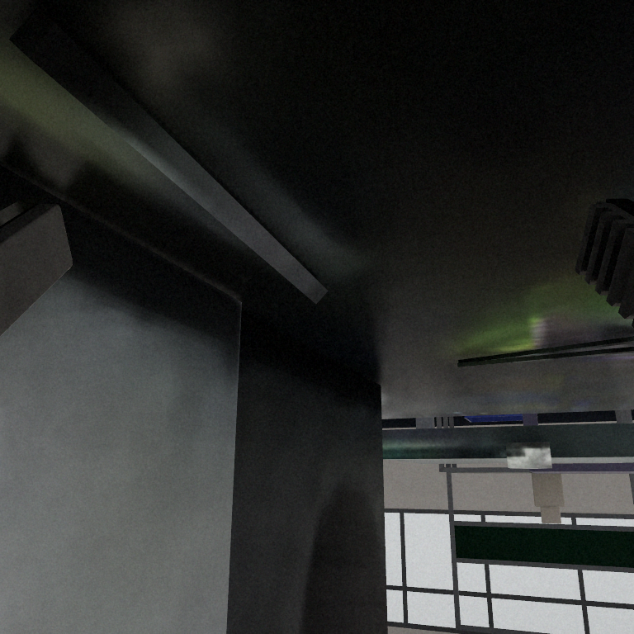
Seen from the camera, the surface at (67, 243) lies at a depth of 3.8 in.
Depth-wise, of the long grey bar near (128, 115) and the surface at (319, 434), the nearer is the long grey bar near (128, 115).
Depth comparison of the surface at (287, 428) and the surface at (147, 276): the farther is the surface at (287, 428).
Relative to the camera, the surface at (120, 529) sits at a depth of 5.1 in.
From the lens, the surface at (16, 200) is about 4.5 in away.
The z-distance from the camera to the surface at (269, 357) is 8.7 in.
